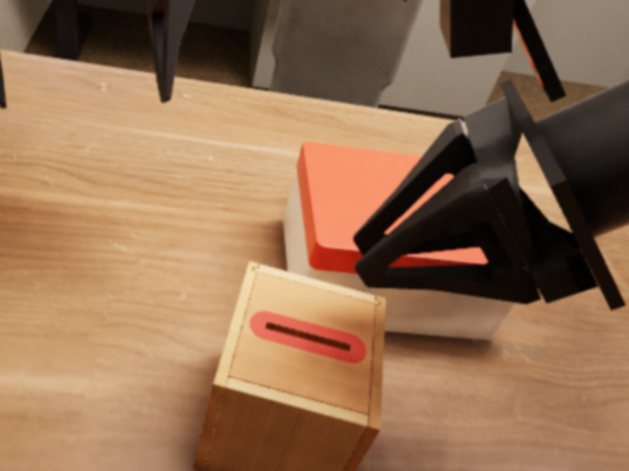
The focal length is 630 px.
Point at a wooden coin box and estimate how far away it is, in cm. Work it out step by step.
Location: (291, 397)
Edges: (218, 365), (381, 409)
Size in pixels = sqrt((381 - 218)^2 + (409 - 365)^2) = 169 px
True size ≈ 8.2 cm
Distance from the camera = focal length * true size / size in pixels = 630 * 8.2 / 169 = 30.6 cm
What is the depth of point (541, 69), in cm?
24.6
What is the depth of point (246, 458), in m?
0.33
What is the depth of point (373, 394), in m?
0.31
